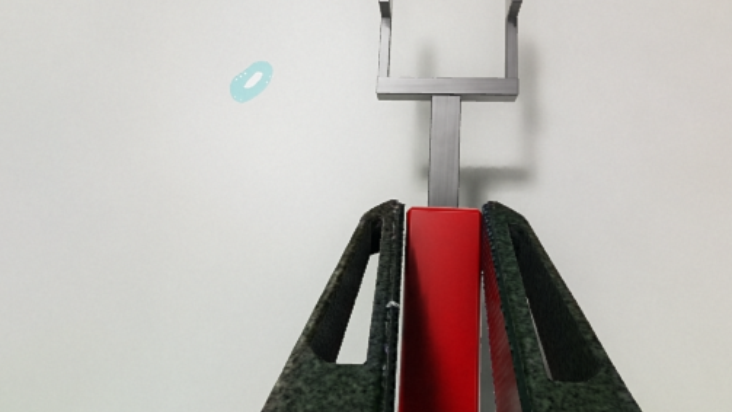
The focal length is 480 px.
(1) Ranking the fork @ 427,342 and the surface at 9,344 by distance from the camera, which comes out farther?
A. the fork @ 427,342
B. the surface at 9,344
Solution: B
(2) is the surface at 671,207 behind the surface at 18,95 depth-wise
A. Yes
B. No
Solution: B
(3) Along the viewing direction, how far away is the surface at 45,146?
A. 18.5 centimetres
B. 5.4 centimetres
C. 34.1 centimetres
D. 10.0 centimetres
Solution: A
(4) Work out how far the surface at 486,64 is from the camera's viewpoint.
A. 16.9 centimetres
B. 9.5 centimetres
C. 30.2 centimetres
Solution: A
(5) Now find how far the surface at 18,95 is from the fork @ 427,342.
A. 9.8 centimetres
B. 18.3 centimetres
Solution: B
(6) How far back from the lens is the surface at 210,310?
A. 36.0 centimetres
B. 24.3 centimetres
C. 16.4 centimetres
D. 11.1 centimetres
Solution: C
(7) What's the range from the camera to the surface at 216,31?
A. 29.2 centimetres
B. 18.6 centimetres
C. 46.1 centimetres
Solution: B
